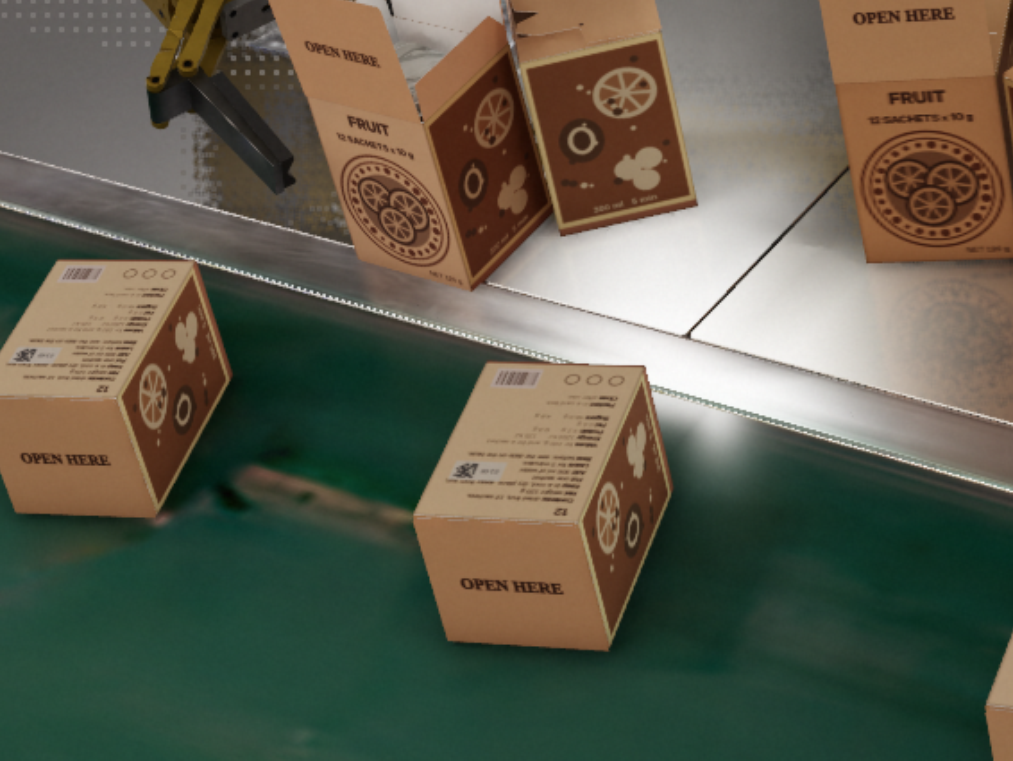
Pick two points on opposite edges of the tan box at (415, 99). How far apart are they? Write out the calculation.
Physical size ≈ 10.0 cm
Opposite edges: (318, 133), (515, 64)
Size in pixels = sqrt((515 - 318)^2 + (133 - 64)^2) = 209 px
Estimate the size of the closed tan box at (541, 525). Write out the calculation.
Physical size ≈ 12.4 cm
Opposite edges: (534, 646), (551, 363)
Size in pixels = sqrt((551 - 534)^2 + (646 - 363)^2) = 284 px
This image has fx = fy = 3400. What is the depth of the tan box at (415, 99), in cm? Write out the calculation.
Distance = focal length * physical size / size in pixels = 3400 * 10.0 / 209 = 162.7 cm
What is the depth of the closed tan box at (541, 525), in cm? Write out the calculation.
Distance = focal length * physical size / size in pixels = 3400 * 12.4 / 284 = 148.5 cm
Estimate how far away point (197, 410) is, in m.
1.60
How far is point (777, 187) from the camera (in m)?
1.67
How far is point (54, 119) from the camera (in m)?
1.87
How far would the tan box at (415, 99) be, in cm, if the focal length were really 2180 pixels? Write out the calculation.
Distance = focal length * physical size / size in pixels = 2180 * 10.0 / 209 = 104.3 cm
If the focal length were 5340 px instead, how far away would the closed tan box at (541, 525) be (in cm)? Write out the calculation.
Distance = focal length * physical size / size in pixels = 5340 * 12.4 / 284 = 233.2 cm
